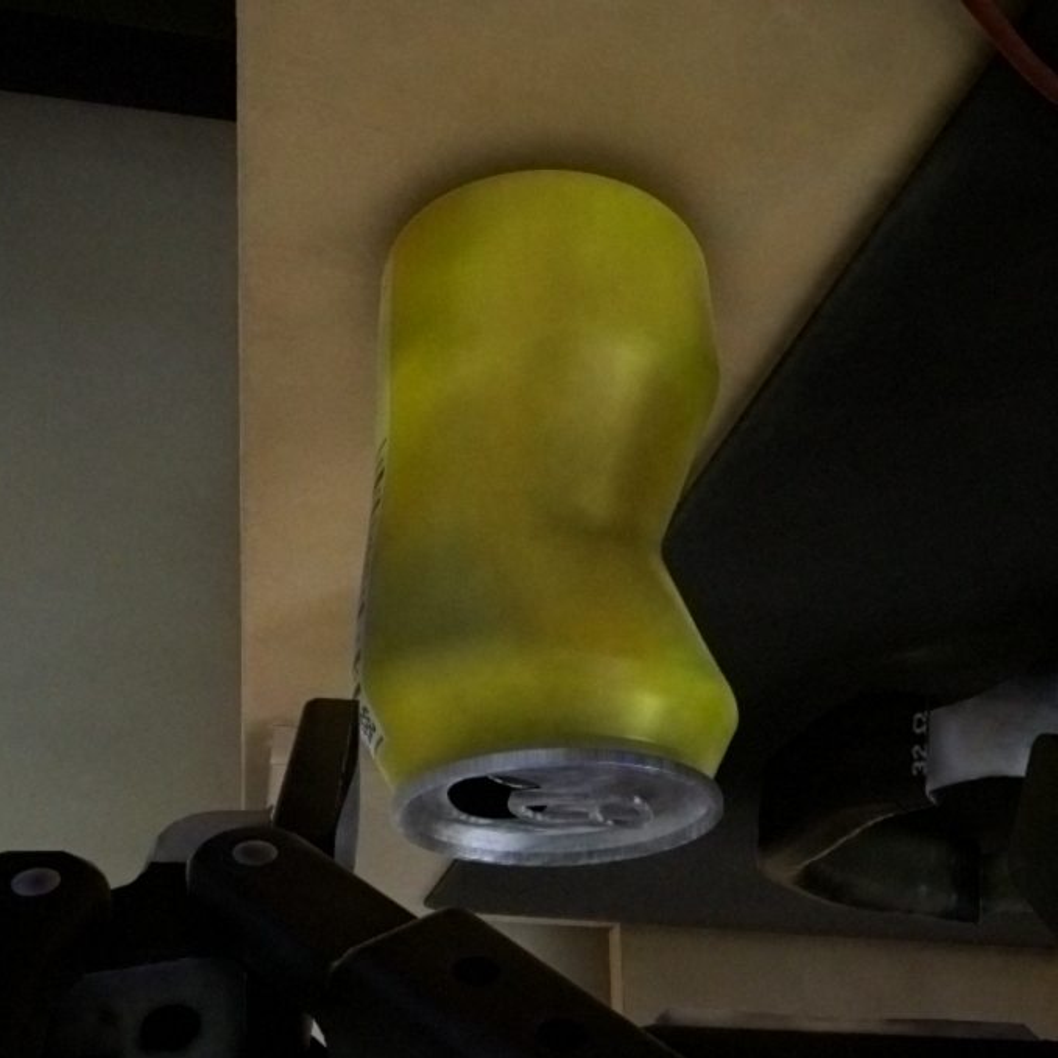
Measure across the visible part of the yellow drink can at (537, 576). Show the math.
True size: about 12.7 cm
Edges: (516, 171), (553, 866)
Size in pixels = sqrt((553 - 516)^2 + (866 - 171)^2) = 696 px
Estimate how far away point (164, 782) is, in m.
0.763
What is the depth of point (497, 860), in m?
0.218
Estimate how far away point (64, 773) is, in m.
0.756
